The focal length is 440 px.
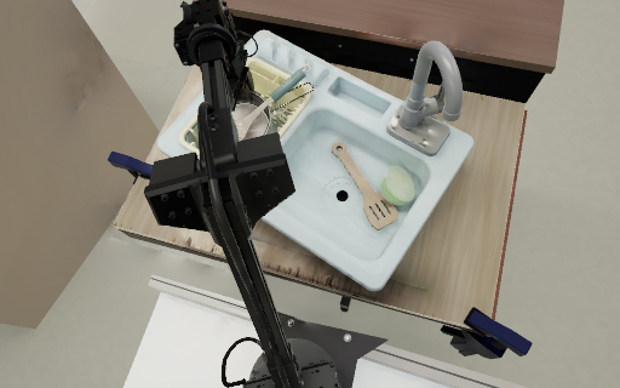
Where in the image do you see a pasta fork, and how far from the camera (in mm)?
(247, 121), 654 mm

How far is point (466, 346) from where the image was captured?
28.08 inches

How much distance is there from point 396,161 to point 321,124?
132mm

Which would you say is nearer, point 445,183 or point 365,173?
point 445,183

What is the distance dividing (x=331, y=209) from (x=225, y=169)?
0.362m

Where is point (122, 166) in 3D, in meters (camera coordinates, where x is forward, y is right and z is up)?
(0.718, -0.305, 0.044)

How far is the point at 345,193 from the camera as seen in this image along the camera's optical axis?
0.696m

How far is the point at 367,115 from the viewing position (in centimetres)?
65.4

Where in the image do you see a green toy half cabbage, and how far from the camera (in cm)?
(396, 188), 62.8 cm

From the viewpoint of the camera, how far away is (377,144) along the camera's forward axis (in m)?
0.665

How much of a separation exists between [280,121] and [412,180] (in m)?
0.233

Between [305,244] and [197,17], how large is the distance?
30.2 centimetres

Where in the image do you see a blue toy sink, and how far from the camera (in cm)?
(351,250), 63.5 cm

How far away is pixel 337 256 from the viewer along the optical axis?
1.884 feet

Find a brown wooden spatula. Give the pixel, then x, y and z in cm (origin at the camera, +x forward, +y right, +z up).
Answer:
(344,154), at (68.9, 5.4, 6.2)

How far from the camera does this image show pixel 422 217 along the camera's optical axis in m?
0.587

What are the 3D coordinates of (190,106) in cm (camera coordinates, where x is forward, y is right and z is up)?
(68.4, -18.5, 13.7)

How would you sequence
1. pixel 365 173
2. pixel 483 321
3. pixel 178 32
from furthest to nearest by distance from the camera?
pixel 365 173 > pixel 483 321 > pixel 178 32

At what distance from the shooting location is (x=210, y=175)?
0.296 m

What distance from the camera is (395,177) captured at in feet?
2.085

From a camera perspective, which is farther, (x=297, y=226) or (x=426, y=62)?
(x=297, y=226)
